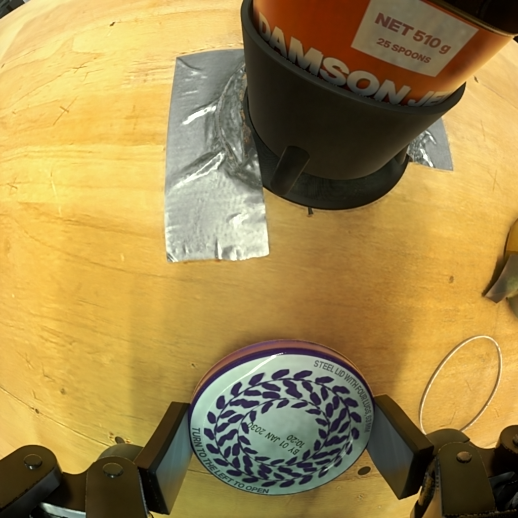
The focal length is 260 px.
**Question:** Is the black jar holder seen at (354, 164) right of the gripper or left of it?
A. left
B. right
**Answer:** B

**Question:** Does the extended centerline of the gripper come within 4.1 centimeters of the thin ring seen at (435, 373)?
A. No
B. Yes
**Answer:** A

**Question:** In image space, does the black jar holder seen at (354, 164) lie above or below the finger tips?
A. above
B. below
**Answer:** A

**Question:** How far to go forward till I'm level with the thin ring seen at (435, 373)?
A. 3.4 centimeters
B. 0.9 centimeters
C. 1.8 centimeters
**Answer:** A

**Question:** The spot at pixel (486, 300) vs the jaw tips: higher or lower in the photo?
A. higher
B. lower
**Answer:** A

